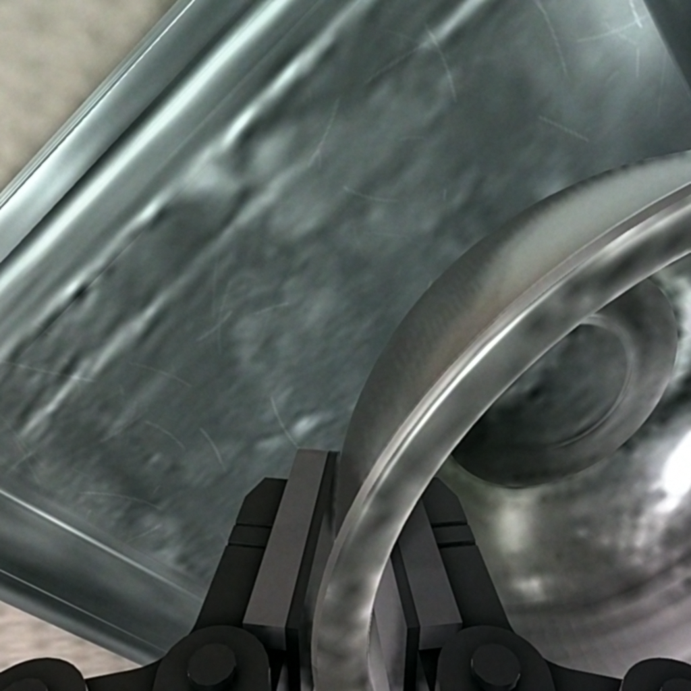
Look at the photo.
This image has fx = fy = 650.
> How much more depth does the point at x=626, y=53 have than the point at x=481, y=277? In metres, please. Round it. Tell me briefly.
About 0.08 meters further away.
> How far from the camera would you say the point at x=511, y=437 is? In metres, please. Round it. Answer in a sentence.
Its depth is about 0.15 meters.
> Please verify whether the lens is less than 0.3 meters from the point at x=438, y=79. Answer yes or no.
Yes
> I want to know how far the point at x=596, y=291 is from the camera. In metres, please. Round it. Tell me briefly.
0.07 meters from the camera.
